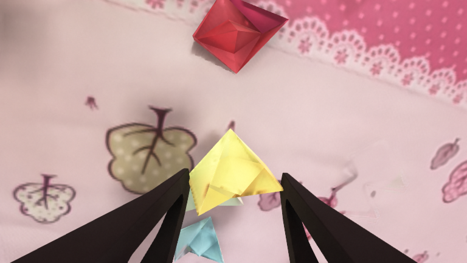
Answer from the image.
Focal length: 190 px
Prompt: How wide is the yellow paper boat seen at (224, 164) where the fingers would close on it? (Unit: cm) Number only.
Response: 4.4

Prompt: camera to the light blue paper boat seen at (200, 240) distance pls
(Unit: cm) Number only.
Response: 20.3

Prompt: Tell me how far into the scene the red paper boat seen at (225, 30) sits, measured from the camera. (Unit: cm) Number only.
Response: 12.6

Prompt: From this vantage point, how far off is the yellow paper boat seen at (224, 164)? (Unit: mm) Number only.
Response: 116

